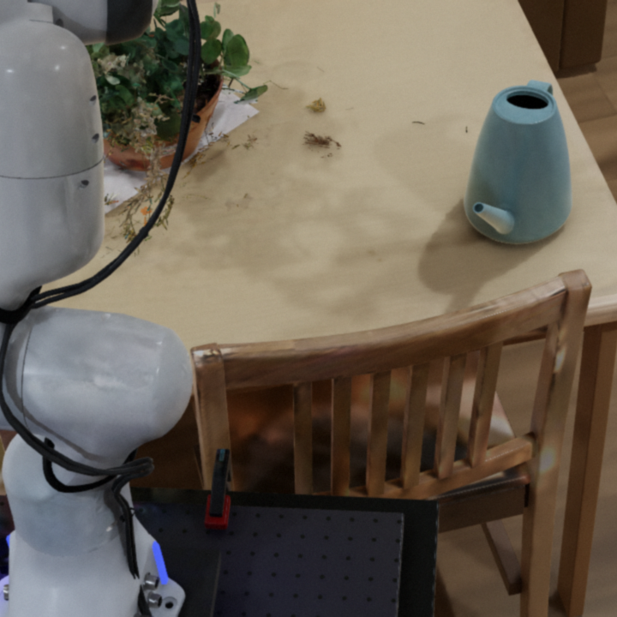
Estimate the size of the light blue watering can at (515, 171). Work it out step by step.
True size: about 19.4 cm
Endpoints: (509, 87), (521, 243)
Size in pixels = sqrt((521 - 509)^2 + (243 - 87)^2) = 156 px
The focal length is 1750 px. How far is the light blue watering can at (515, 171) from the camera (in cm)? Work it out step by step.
Depth = focal length * true size / size in pixels = 1750 * 19.4 / 156 = 217.6 cm
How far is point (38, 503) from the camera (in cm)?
154.3
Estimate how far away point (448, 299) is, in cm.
214.6
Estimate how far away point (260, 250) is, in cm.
221.0
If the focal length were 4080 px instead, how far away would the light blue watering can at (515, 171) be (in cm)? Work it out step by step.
Depth = focal length * true size / size in pixels = 4080 * 19.4 / 156 = 507.4 cm
